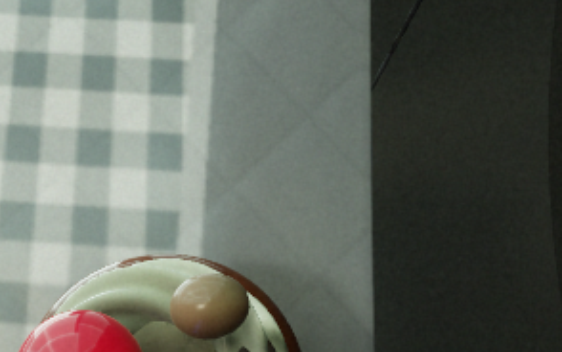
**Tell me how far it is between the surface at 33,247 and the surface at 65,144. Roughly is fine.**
3cm

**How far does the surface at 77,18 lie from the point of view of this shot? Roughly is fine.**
21cm

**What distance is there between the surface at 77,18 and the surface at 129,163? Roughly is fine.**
5cm

